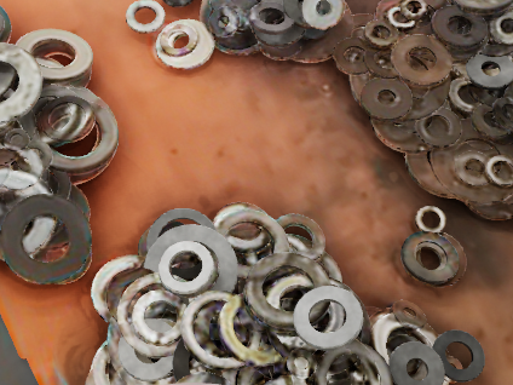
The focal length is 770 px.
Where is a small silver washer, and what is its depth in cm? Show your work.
Position in the image: (145, 3)
Edges: (125, 16), (164, 16)
Size in pixels = 164 - 125 = 39 px
Physical size: about 1.1 cm
Depth = focal length * physical size / size in pixels = 770 * 1.1 / 39 = 21.7 cm
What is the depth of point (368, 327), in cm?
17.9
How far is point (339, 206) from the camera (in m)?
0.20
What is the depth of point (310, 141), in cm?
21.3
